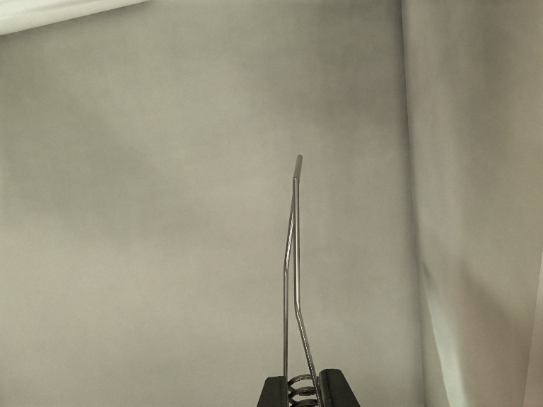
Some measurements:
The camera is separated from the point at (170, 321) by 145mm.
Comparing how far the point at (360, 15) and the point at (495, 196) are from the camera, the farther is the point at (360, 15).
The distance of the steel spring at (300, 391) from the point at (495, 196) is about 59mm.
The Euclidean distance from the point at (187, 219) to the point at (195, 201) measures 7mm.
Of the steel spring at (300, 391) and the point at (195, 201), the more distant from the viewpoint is the point at (195, 201).
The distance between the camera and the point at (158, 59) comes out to 103mm.
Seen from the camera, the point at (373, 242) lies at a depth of 132mm.
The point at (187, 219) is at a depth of 126mm.
